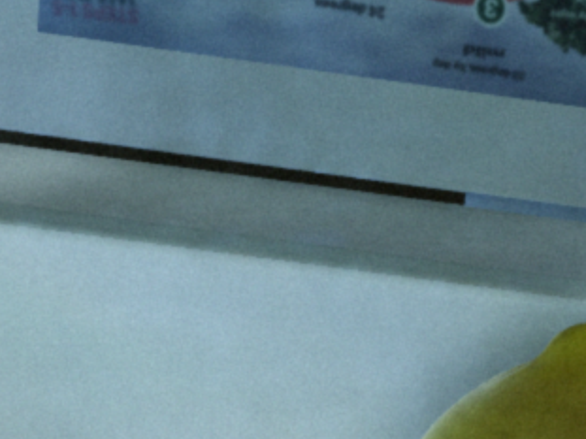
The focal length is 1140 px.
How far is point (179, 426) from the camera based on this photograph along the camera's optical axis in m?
0.20

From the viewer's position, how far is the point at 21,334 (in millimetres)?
203

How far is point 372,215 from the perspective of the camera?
322mm

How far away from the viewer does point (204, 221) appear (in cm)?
28.5

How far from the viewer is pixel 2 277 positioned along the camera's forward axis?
0.20m

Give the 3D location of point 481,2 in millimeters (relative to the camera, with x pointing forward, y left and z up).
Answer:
(347, -57, 65)

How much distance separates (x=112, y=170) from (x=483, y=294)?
17.4 cm

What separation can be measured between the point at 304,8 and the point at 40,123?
0.291ft

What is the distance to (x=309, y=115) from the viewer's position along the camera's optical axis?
358 mm

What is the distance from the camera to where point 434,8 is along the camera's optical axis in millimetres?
349

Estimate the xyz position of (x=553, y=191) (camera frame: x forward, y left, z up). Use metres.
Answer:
(0.356, -0.082, 0.009)

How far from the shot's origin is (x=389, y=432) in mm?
200

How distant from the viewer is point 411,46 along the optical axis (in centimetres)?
35.1

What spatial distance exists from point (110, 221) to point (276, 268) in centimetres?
3.3

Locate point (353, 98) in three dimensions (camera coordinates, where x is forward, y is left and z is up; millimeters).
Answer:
(356, -19, 37)
